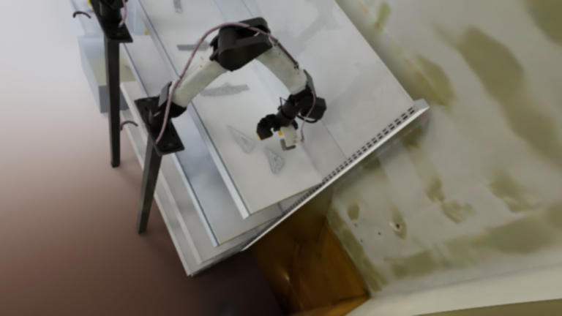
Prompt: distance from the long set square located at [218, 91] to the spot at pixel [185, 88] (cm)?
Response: Approx. 35 cm.

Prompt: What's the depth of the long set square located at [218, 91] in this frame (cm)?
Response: Approx. 111 cm.

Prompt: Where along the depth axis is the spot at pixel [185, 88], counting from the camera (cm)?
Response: Approx. 77 cm.

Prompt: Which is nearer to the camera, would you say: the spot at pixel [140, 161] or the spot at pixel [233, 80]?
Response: The spot at pixel [233, 80].

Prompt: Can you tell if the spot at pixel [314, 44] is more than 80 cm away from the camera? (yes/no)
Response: Yes.

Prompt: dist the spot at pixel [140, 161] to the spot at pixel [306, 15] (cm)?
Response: Approx. 143 cm.

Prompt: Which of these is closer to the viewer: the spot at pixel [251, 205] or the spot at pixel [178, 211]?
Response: The spot at pixel [251, 205].

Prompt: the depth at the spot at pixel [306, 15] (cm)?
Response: Approx. 98 cm.

